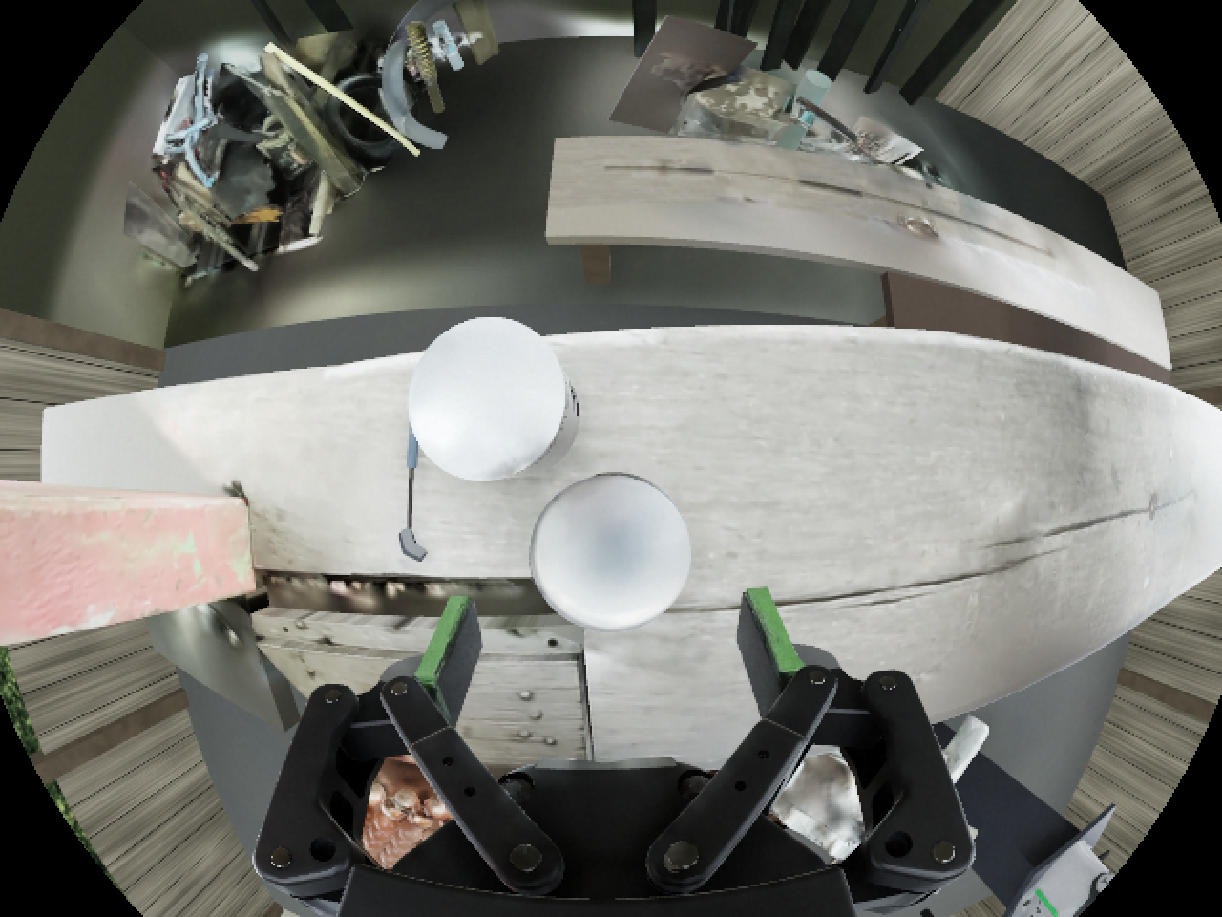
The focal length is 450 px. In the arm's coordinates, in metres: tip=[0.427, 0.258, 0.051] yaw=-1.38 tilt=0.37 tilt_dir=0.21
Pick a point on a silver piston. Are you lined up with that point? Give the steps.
Silver piston: pixel (487, 409)
Going straight down, the gripper lands at: (609, 580)
Gap right in the picture ≈ -0.046 m
Gap up in the picture ≈ 0.070 m
Picture right, in the arm's axes = (cos(yaw), sin(yaw)) = (cos(-1.38), sin(-1.38)) = (0.190, -0.982)
Picture up, in the arm's axes = (-sin(yaw), cos(yaw)) = (0.982, 0.190)
Move = gap right × picture right + gap up × picture up = -0.046 × (0.190, -0.982) + 0.070 × (0.982, 0.190) = (0.060, 0.058) m
Goal = tip + move = (0.427, 0.258) + (0.060, 0.058) = (0.487, 0.316) m
Length of the move = √(0.060² + 0.058²) = 0.083 m
Lined up (within 0.02 m)? 0.083 ≥ 0.02, so no
